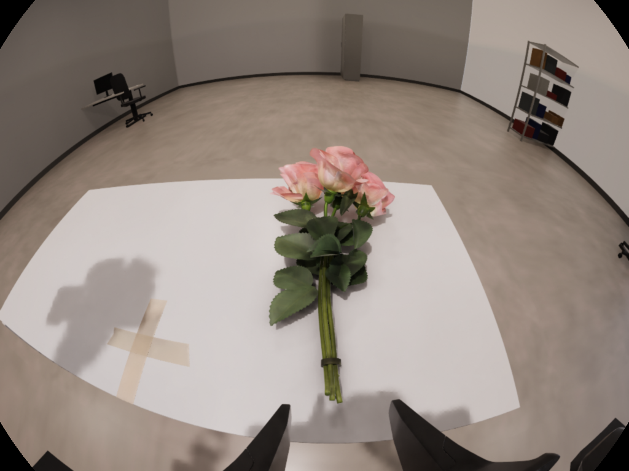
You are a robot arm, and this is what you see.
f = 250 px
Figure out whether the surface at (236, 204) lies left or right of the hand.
left
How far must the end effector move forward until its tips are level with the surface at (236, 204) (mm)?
304
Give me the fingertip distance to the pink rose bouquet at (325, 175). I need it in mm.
249
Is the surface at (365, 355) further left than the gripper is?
No
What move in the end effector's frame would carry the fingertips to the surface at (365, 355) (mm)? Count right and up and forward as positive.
[36, -46, 112]
